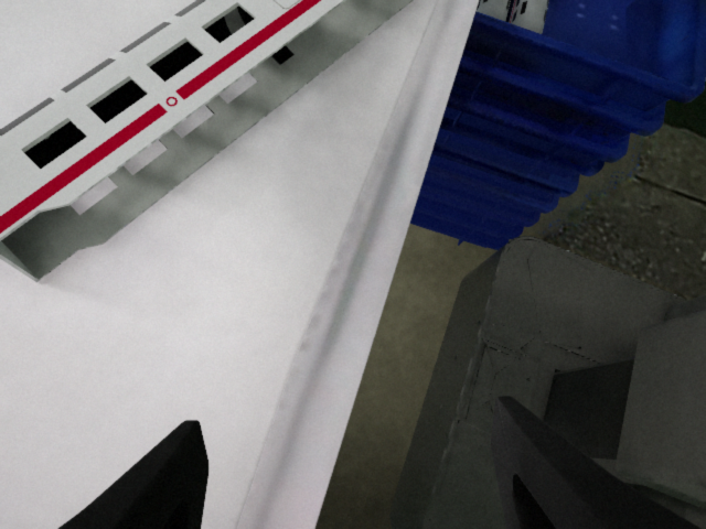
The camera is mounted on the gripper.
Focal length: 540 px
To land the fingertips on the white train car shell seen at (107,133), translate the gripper 3 inches to the left, 2 inches up and 3 inches forward.
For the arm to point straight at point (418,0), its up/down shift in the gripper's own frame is 3 inches up.
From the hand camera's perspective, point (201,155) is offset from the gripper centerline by 1 inch up.
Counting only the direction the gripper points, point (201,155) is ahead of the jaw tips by 4 inches.
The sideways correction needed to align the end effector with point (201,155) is 2 inches to the left.
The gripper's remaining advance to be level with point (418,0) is 7 inches.
